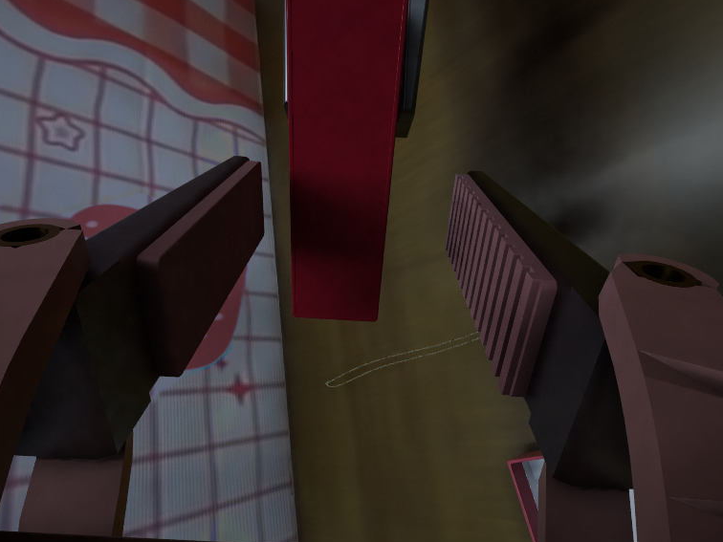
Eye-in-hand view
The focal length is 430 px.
From where the picture was taken, the surface at (670, 36) is about 204 mm away.
In this image, the depth of the red box lid at (328, 120) is roughly 97 mm.
The straight-line distance between the red box lid at (328, 120) and the surface at (219, 357) is 284 mm.
The picture puts the surface at (90, 186) at a depth of 308 mm.
Straight-line distance, the surface at (326, 158) to the surface at (670, 36): 205 mm.
The distance from the surface at (90, 186) to the surface at (318, 402) is 234 mm.
